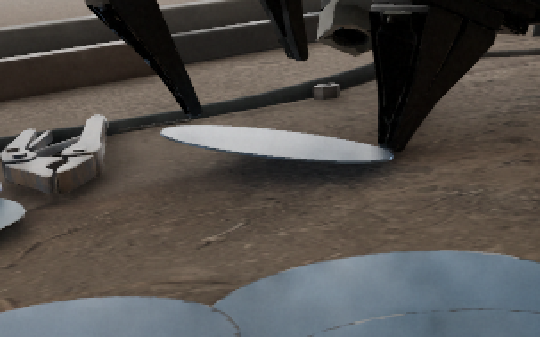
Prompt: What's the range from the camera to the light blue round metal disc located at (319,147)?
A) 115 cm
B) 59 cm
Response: B

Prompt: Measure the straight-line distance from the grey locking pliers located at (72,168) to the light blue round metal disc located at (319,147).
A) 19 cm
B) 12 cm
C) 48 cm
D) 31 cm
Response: B

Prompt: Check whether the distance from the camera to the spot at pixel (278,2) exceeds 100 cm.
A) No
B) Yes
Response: A

